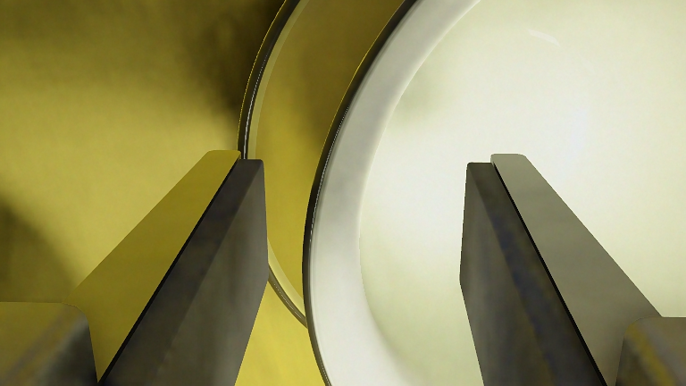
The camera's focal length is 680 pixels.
In three-dimensional space, how far apart are pixel (292, 373) and pixel (247, 181)?
a. 8.5 centimetres
b. 17.7 centimetres
c. 37.0 centimetres
d. 4.1 centimetres

a

In three-dimensional space, how far apart are pixel (66, 225) and pixel (562, 153)?
a. 31.9 centimetres
b. 9.7 centimetres
c. 21.5 centimetres
d. 14.5 centimetres

b

In three-dimensional space, how far apart are pixel (248, 121) and pixel (270, 231)?

2.1 centimetres.

